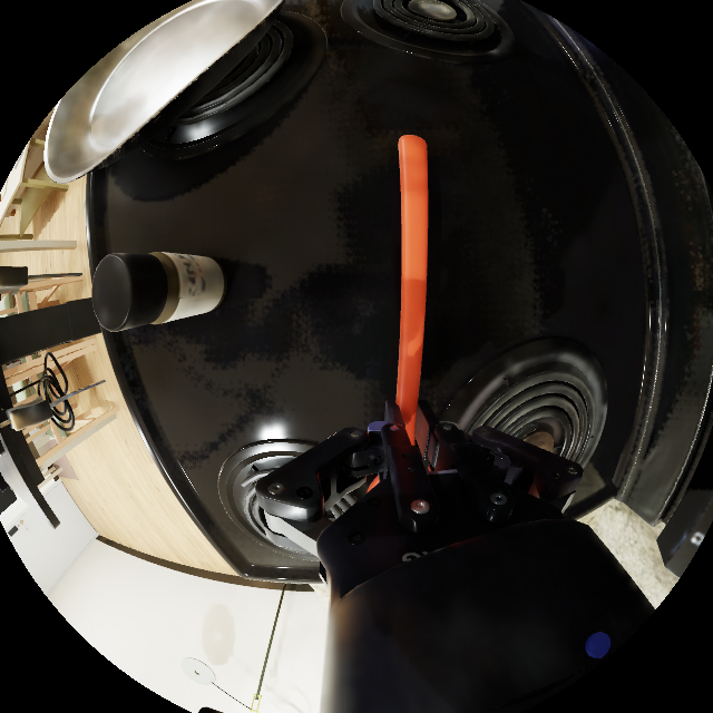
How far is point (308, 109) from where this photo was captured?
0.141 m

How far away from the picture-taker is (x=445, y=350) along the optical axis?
0.186 metres

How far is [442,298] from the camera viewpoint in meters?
0.176

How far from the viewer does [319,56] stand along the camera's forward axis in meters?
0.120

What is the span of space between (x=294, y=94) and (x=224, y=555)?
493 mm

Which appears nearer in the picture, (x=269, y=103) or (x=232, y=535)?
(x=269, y=103)

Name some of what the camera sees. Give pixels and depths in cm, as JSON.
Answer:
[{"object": "spice jar", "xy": [139, 282], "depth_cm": 9.2}, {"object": "red spatula", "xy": [410, 355], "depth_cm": 14.9}, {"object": "coil", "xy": [541, 438], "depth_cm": 19.3}]

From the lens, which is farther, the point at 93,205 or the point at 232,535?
the point at 232,535

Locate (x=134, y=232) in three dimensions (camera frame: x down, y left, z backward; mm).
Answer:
(-112, 201, -167)

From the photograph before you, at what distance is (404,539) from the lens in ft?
0.206

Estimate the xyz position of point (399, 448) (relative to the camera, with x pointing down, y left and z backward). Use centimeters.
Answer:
(3.5, -1.7, -9.9)

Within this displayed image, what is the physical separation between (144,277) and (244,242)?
0.090 m

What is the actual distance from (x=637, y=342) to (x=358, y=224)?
0.305 meters

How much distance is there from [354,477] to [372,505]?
4.4 centimetres

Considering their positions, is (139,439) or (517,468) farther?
(139,439)

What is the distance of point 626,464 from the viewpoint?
20.6 centimetres

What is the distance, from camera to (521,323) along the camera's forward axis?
178 millimetres

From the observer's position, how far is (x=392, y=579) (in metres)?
0.036
